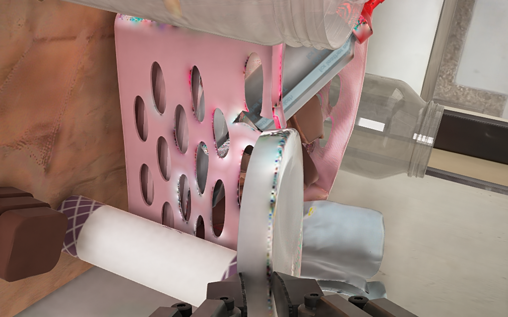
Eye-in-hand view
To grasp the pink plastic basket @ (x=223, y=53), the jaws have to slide left.
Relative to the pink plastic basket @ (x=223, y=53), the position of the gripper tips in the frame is lower.
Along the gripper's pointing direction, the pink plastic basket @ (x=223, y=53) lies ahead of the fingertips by 137 mm.
